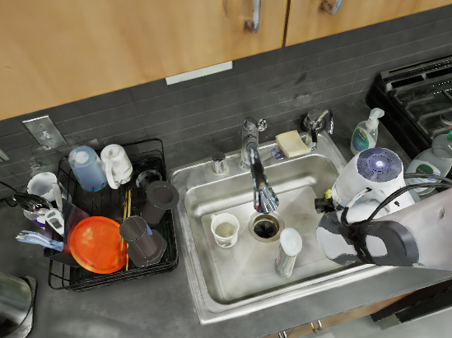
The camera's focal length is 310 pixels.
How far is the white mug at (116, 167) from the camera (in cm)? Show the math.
Actual span ≈ 11.8 cm
Edge pixels: (108, 145), (123, 183)
Span in pixels = √((123 − 108)² + (183 − 145)²) = 41 px
Depth = focal length × actual span / span in pixels = 310 × 11.8 / 41 = 89.2 cm
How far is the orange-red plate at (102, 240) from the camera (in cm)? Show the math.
Actual span ≈ 14.5 cm
Edge pixels: (70, 245), (126, 245)
Span in pixels = 126 − 70 = 56 px
Depth = focal length × actual span / span in pixels = 310 × 14.5 / 56 = 80.3 cm
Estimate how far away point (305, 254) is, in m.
0.95
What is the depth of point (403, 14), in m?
0.47
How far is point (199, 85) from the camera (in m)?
0.84
